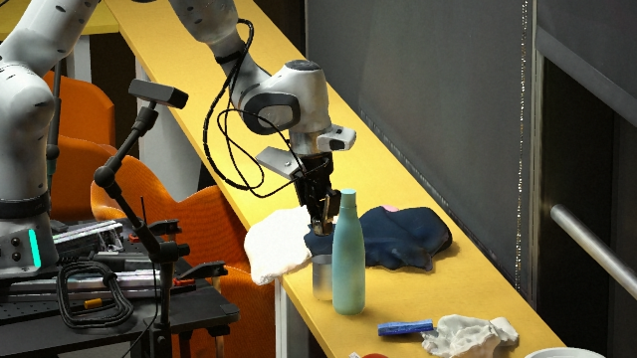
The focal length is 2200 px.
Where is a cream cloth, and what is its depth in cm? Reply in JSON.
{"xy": [274, 251], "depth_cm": 485.6}
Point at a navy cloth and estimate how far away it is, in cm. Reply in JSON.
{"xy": [426, 232], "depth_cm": 484.3}
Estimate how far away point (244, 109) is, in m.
4.27
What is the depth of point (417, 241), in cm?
481.5
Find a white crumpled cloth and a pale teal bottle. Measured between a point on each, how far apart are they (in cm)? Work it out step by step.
White crumpled cloth: pixel (477, 335), depth: about 427.7 cm
Pale teal bottle: pixel (342, 281), depth: about 450.0 cm
Difference in the image plane: about 27.6 cm
Depth difference = 450.0 - 427.7 = 22.3 cm
Distance = sqrt(difference in the image plane^2 + depth difference^2) = sqrt(27.6^2 + 22.3^2) = 35.5 cm
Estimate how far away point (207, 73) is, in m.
6.24
